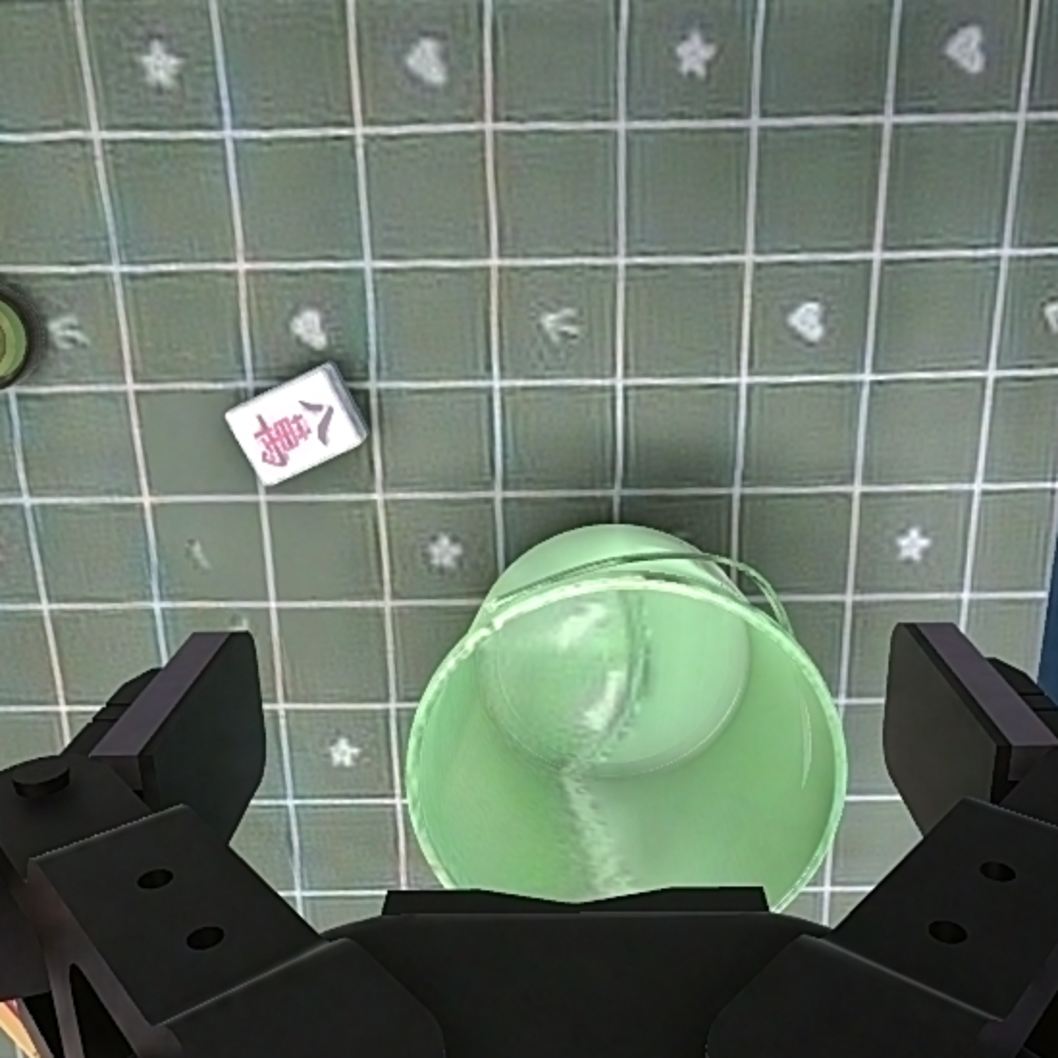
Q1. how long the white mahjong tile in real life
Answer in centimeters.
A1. Around 4.7 cm

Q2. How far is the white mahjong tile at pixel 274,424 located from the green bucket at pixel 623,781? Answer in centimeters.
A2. Around 21.5 cm

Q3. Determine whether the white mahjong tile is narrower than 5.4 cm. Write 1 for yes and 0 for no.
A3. 1

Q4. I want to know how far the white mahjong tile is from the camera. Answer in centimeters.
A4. Around 42.6 cm

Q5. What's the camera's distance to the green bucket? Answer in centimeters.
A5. Around 49.3 cm

